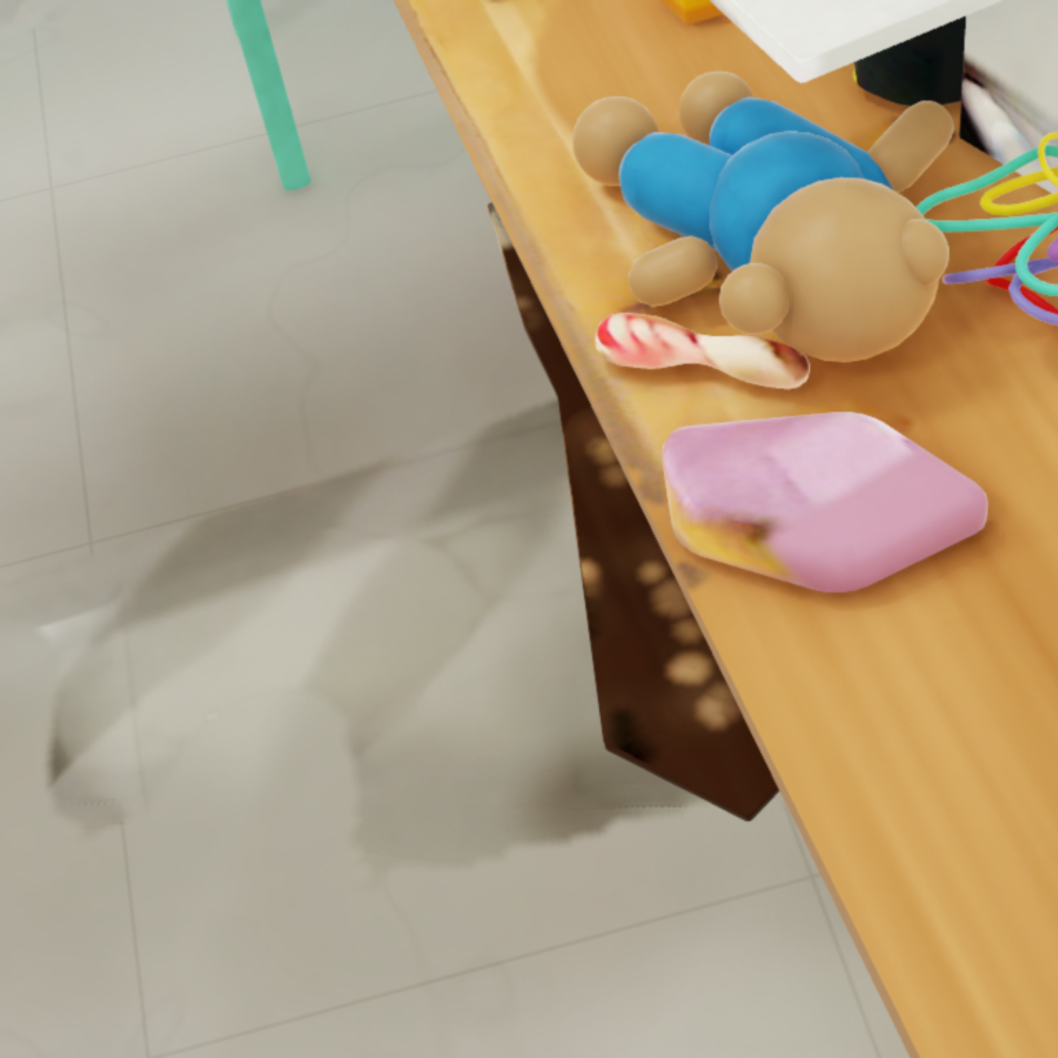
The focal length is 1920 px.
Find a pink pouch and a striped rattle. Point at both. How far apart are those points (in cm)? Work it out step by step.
Pink pouch: at (825, 471), depth ≈ 98.9 cm
Striped rattle: at (644, 343), depth ≈ 106.9 cm
Offset across the image ≈ 11.6 cm
Depth offset = 106.9 - 98.9 = 8.0 cm
Distance = √(offset across the image² + depth offset²) = √(11.6² + 8.0²) = 14.1 cm
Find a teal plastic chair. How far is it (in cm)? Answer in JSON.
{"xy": [254, 48], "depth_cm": 219.0}
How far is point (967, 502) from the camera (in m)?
0.968
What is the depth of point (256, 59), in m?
2.202
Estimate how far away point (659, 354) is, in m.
1.070
